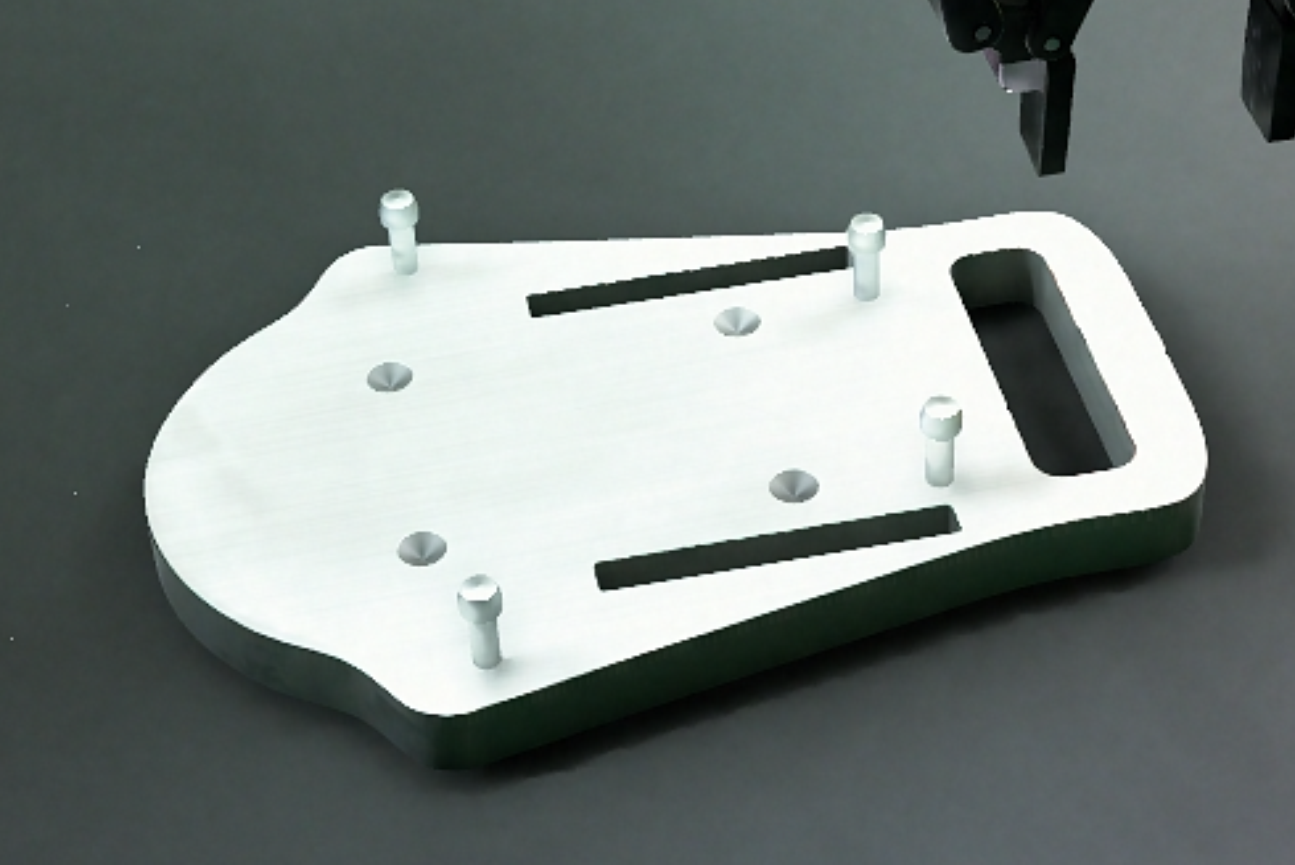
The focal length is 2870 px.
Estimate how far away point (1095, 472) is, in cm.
78.6
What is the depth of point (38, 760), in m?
0.729
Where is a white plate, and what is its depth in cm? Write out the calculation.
Location: (733, 400)
Edges: (156, 563), (1123, 270)
Size in pixels = sqrt((1123 - 156)^2 + (563 - 270)^2) = 1010 px
True size ≈ 28.3 cm
Depth = focal length * true size / size in pixels = 2870 * 28.3 / 1010 = 80.4 cm
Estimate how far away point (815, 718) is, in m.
0.724
